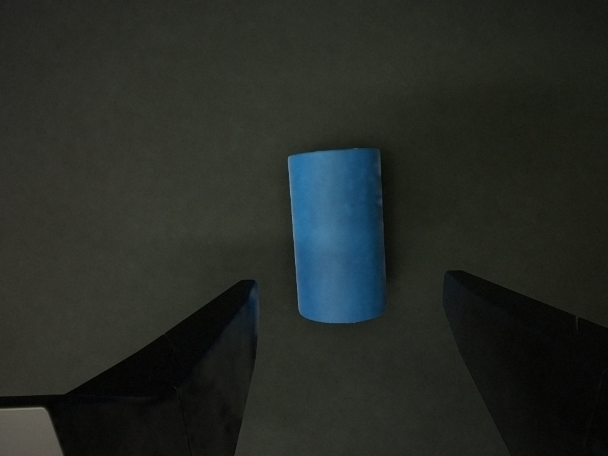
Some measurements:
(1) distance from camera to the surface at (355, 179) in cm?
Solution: 13
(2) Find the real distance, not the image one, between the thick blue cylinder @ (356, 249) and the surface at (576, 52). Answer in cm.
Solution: 12
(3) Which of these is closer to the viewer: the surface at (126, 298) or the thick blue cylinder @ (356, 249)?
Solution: thick blue cylinder @ (356, 249)
